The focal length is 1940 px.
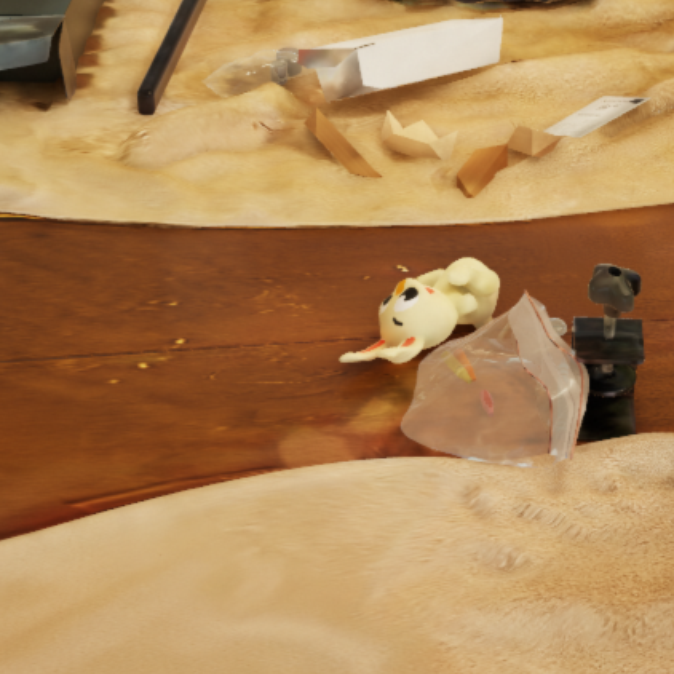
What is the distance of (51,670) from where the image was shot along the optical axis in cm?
118.7

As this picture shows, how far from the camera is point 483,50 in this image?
1.742m

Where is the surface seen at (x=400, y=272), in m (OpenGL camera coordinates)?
(0.050, 0.051, -1.541)

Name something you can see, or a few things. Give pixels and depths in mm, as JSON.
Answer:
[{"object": "clear plastic bag", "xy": [497, 401], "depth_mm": 1347}, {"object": "yellow toy", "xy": [428, 304], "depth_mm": 1419}, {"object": "light wooden zigzag block", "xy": [419, 134], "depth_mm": 1654}, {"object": "white cardboard box", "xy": [440, 53], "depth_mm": 1712}, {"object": "black rod", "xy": [158, 74], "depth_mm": 1742}]

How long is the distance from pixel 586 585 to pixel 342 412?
0.810 ft

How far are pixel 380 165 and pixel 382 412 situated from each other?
1.075ft

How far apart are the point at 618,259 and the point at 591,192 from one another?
9.2 centimetres

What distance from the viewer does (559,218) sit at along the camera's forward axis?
159.9 cm

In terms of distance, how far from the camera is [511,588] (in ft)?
4.053

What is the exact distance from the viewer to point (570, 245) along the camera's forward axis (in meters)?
1.567

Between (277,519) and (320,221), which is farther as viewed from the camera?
(320,221)

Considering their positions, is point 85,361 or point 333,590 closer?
point 333,590

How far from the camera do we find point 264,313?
1499 mm

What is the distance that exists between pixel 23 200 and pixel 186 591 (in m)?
0.501

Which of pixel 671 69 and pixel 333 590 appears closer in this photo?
pixel 333 590

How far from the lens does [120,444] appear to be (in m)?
1.374

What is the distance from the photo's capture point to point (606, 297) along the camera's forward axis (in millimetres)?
1308

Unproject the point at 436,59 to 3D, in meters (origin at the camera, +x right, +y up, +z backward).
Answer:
(0.088, 0.245, -1.712)
